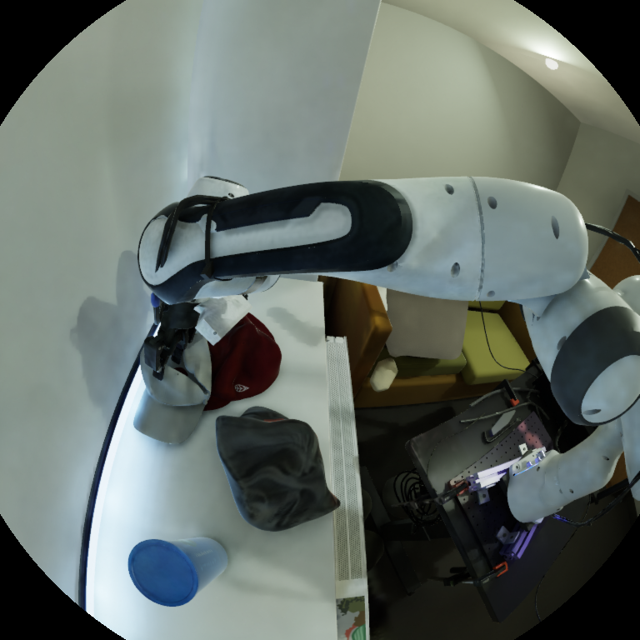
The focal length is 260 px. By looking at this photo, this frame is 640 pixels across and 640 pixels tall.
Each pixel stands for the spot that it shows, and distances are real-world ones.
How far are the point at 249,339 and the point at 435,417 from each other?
1.377 meters

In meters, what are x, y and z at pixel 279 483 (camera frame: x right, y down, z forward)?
(-0.057, 0.230, 0.309)

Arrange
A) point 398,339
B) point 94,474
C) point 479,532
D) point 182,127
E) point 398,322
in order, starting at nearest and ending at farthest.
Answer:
1. point 94,474
2. point 479,532
3. point 182,127
4. point 398,339
5. point 398,322

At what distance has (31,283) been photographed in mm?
165

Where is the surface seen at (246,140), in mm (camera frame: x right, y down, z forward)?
(-186, -452, 521)

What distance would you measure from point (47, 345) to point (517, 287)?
0.512 metres

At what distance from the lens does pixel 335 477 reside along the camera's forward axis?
56.3 centimetres

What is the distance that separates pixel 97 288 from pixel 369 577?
55.01 inches

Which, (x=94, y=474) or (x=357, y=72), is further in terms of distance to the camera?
(x=357, y=72)

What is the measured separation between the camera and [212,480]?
37.2 cm

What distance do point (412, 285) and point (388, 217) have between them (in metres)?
0.059

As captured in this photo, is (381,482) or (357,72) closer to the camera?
(357,72)

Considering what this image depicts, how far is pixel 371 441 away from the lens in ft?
4.114

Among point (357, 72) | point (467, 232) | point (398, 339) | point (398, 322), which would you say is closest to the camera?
point (467, 232)

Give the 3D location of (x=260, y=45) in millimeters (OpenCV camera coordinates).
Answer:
(-138, -638, 341)

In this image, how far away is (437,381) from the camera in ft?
4.148

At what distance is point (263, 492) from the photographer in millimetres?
293

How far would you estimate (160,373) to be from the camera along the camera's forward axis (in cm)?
39.0

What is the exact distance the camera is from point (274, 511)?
28.8cm

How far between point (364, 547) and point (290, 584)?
253 mm

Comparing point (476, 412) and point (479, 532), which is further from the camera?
point (476, 412)

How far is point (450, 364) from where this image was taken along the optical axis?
1217 millimetres

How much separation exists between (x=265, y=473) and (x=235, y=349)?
0.241 metres
